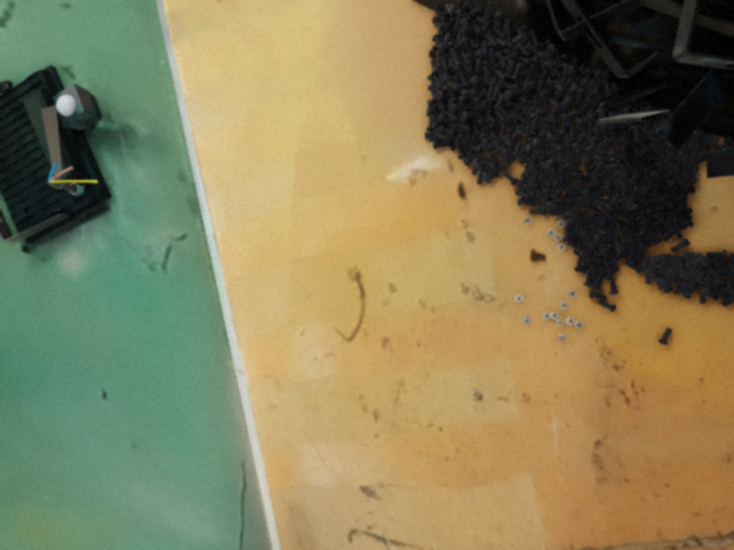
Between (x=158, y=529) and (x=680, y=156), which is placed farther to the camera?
(x=158, y=529)

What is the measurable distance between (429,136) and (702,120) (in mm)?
230

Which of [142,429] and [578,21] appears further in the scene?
[142,429]

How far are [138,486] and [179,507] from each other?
57 millimetres

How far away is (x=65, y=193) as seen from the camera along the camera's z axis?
642 millimetres

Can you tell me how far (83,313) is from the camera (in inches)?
26.04

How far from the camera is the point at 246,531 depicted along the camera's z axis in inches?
24.40

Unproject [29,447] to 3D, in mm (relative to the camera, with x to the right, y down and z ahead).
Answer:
(-419, 214, 679)

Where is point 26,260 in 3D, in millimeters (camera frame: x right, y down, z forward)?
(-420, -18, 677)

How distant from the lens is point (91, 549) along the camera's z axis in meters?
0.662

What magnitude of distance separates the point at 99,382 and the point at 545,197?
21.57 inches

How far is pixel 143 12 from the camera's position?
0.641 meters

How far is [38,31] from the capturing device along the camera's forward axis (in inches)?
26.41

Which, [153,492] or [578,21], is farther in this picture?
[153,492]

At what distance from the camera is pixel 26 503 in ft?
2.233

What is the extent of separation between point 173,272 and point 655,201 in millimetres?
509

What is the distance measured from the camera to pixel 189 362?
2.075 ft
